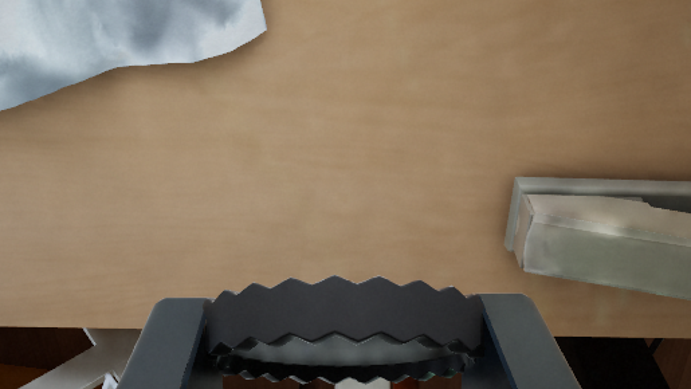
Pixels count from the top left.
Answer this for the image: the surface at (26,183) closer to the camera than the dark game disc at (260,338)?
Nope.
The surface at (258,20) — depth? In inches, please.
Somewhere near 10.7 inches.
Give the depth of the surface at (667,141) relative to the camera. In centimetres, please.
I'd say 30.0 centimetres.
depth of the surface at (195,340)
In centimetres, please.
The depth is 6.7 centimetres.
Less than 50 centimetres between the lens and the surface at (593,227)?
Yep.
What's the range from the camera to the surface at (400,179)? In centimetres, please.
Looks like 31.2 centimetres.
